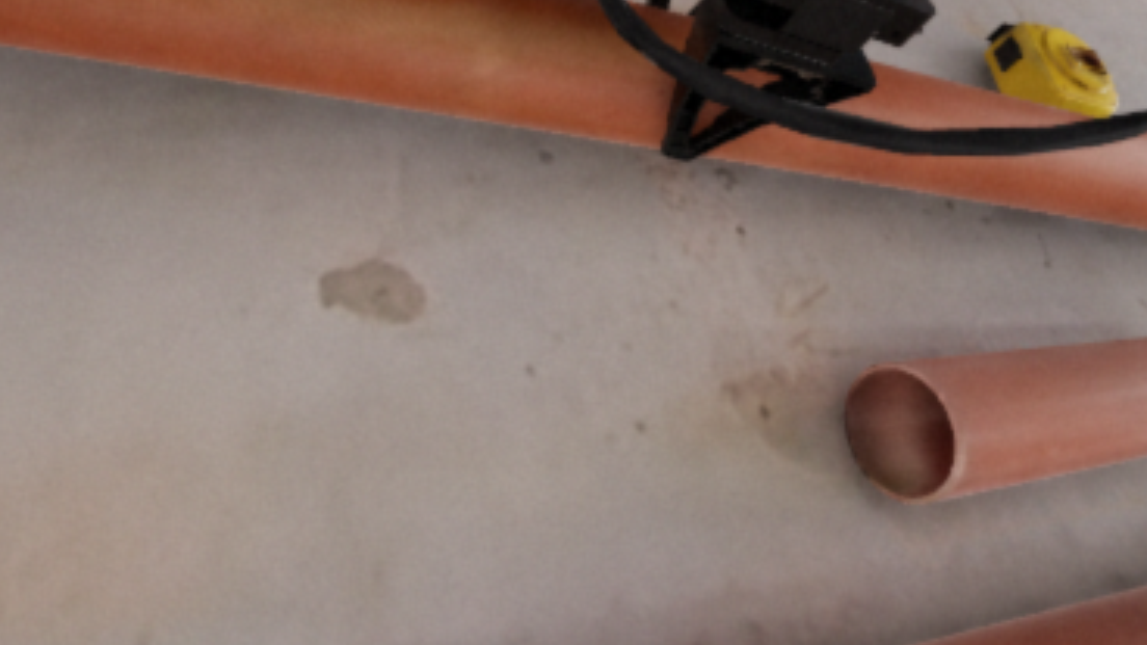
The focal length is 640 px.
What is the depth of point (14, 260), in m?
0.210
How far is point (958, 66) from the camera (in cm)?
46.8
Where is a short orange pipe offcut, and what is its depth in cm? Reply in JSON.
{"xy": [1033, 434], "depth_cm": 25.1}
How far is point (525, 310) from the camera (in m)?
0.264
